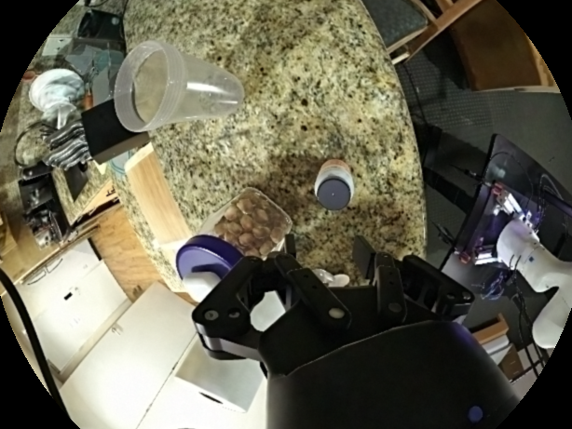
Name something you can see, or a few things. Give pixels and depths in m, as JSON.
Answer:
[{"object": "knife block", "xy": [100, 128], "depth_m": 0.318}, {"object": "tall clear container", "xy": [166, 92], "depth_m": 0.135}]

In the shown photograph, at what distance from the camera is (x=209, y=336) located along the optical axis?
0.068m

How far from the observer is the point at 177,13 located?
0.779 feet

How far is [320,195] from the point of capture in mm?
232

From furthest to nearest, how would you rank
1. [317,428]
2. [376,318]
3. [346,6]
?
[346,6]
[376,318]
[317,428]

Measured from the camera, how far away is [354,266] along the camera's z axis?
386 mm

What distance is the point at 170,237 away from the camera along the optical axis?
0.620 metres

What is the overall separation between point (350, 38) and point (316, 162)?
0.215 meters

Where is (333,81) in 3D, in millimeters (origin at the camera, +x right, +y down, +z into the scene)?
(72, -201, 260)

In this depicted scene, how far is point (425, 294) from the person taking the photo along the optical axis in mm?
98

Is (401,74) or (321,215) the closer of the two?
(321,215)

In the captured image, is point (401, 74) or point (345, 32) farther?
point (401, 74)

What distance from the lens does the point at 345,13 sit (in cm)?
20.2

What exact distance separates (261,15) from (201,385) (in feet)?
1.913

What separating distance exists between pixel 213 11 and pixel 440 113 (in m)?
1.322

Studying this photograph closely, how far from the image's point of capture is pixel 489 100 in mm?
742

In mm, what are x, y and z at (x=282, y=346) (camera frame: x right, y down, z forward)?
(-1, 46, 61)

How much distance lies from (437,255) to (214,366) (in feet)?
5.565
